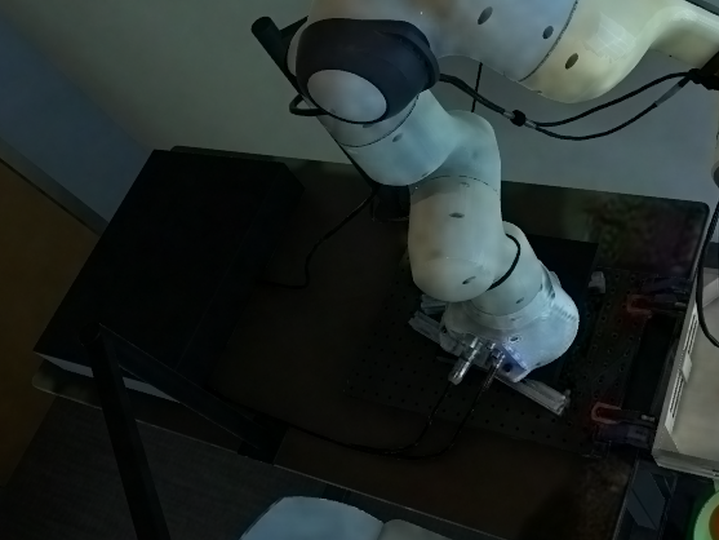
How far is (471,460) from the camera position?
4.173 ft

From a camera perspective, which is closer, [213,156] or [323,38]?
[323,38]

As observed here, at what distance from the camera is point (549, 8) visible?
66.6 centimetres

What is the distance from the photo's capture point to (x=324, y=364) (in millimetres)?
1491

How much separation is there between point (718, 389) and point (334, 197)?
2.778 ft

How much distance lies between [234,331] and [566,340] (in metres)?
0.664

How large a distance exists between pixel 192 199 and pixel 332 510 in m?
0.688

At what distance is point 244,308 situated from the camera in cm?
163.8

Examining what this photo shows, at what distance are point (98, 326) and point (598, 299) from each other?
2.366ft

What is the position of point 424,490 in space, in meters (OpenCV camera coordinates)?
(0.098, 0.334, 1.283)

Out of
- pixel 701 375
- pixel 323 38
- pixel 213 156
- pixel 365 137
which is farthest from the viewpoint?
pixel 213 156

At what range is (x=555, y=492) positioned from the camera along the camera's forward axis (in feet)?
3.893

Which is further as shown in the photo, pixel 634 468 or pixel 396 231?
pixel 396 231

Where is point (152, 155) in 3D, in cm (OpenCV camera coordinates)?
(-42.6, -23.8, 186.1)

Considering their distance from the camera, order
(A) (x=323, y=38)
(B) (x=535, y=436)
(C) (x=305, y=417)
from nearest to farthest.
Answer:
(A) (x=323, y=38) → (B) (x=535, y=436) → (C) (x=305, y=417)

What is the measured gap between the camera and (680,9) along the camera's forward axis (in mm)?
748

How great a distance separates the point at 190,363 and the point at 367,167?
2.460 ft

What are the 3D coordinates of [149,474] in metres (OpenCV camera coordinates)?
(-0.239, 0.236, 1.016)

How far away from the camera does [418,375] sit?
4.520ft

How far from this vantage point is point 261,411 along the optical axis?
1.500 metres

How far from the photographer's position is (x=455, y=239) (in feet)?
3.115

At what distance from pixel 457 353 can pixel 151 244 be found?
2.304 feet

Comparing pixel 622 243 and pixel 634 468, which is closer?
pixel 634 468
